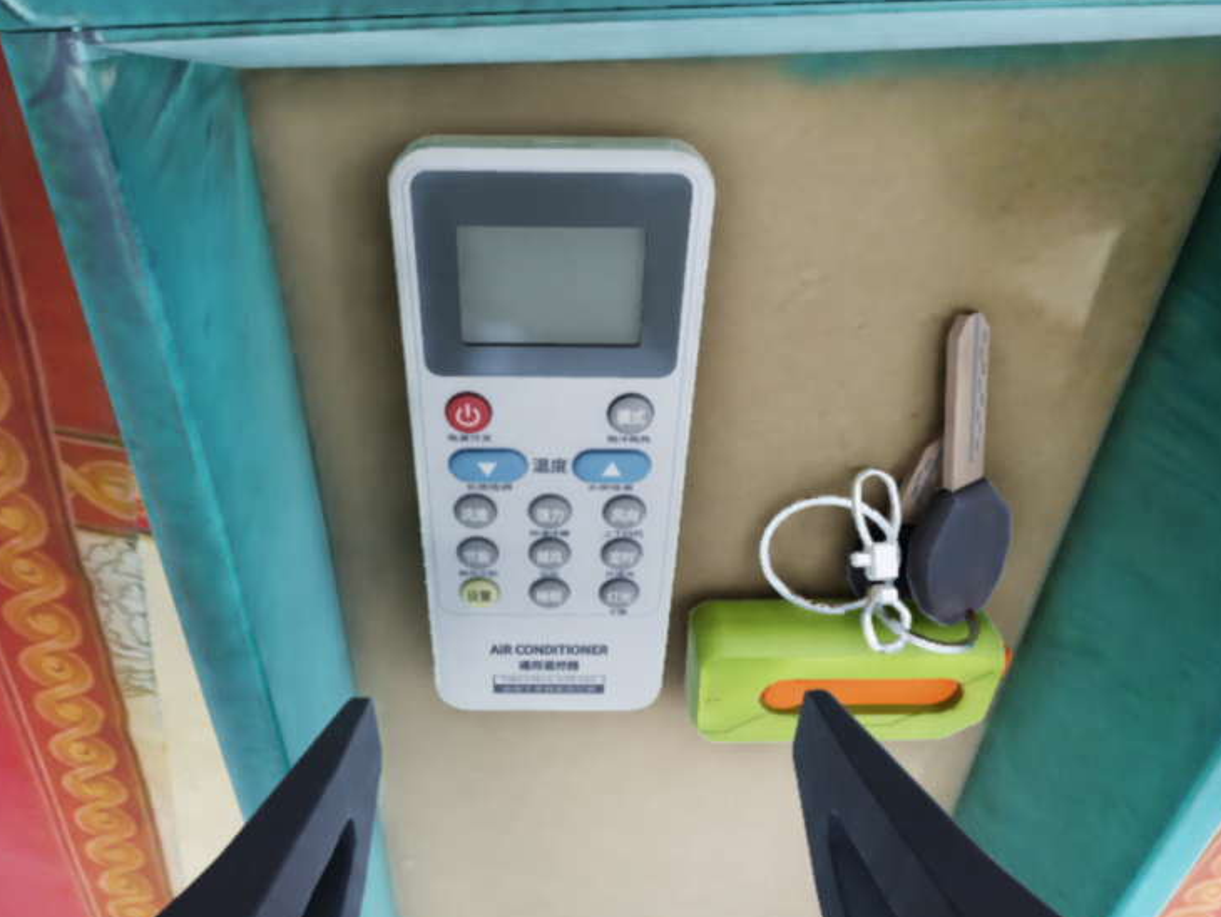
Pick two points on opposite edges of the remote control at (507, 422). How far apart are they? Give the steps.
Real size ≈ 5.3 cm
Endpoints: (409, 422), (689, 422)
Size in the image = 689 - 409 = 280 px
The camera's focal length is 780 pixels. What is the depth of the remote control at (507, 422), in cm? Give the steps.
Depth = focal length · real size / size in the image = 780 · 5.3 / 280 = 14.8 cm
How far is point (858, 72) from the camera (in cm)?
13.2
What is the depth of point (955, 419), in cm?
15.7
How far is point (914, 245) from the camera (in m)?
0.147
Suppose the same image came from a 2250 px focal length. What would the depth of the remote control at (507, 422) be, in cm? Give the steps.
Depth = focal length · real size / size in the image = 2250 · 5.3 / 280 = 42.6 cm
